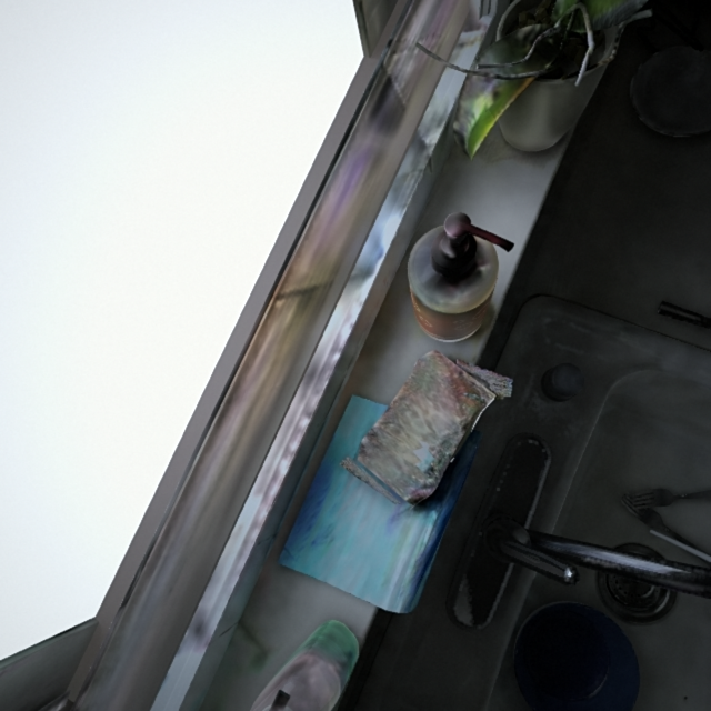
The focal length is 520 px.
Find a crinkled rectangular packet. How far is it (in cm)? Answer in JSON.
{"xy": [451, 404], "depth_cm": 42.7}
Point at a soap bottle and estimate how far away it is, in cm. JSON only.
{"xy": [441, 319], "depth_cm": 37.9}
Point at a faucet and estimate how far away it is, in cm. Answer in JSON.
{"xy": [528, 451], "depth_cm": 65.9}
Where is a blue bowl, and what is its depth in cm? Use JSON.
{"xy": [582, 674], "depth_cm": 77.3}
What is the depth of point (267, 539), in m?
0.427
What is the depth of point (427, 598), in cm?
65.5
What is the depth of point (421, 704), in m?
0.638
